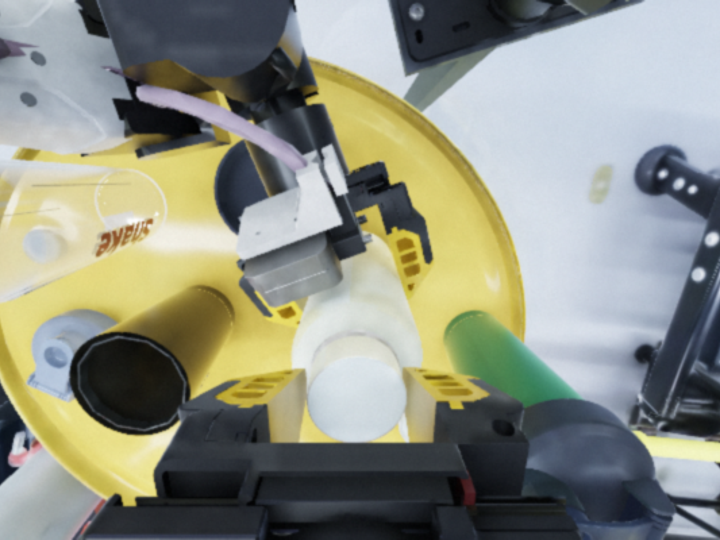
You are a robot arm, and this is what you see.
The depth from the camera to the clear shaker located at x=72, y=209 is 23.4 cm.
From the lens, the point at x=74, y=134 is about 17.3 cm away.
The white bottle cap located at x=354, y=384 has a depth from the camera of 15.3 cm.
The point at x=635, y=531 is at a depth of 17.9 cm.
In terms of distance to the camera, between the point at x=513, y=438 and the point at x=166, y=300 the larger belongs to the point at x=166, y=300.
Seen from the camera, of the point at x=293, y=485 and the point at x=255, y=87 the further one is the point at x=255, y=87.
